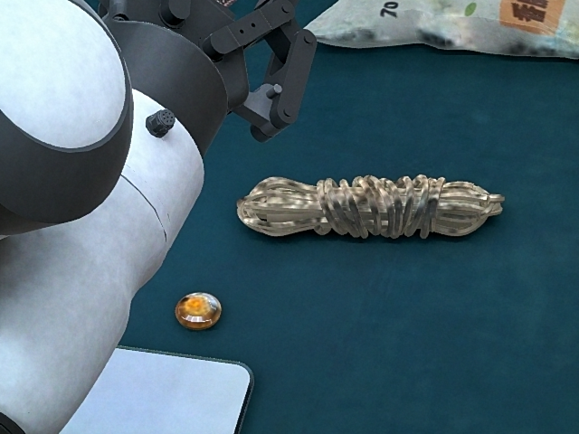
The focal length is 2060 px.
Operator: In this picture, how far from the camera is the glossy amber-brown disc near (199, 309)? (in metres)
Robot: The glossy amber-brown disc near (199, 309) sits about 1.34 m away.
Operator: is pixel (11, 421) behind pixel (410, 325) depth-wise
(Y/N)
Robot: N.
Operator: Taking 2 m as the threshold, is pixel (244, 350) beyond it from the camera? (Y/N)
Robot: N.
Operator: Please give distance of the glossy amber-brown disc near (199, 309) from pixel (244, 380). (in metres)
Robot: About 0.06 m apart.
